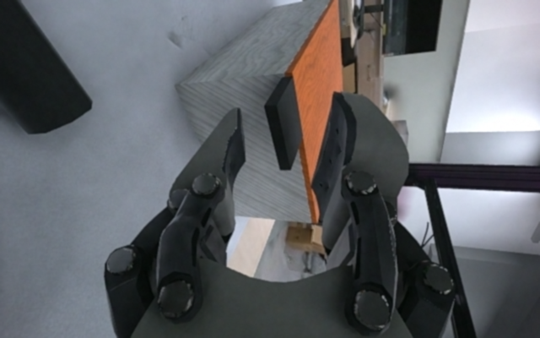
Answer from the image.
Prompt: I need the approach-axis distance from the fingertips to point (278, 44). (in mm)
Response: 74 mm

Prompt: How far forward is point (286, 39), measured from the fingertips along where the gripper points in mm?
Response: 83 mm

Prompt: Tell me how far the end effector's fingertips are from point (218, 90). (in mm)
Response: 46 mm

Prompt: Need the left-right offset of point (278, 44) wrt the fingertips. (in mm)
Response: left: 4 mm

